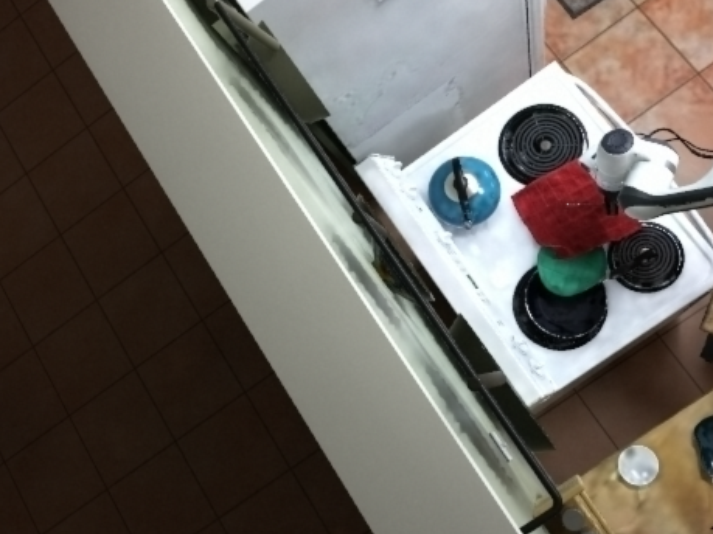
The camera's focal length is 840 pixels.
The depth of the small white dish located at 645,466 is 2.15m.
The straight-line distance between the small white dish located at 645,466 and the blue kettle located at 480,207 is 0.78m.
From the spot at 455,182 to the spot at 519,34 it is 0.74m.
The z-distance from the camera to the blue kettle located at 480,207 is 2.26m.
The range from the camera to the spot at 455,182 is 2.18m.
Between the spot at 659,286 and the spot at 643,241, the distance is 0.12m.
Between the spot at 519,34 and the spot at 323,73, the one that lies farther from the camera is the spot at 519,34.
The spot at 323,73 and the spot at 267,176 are 1.06m apart.
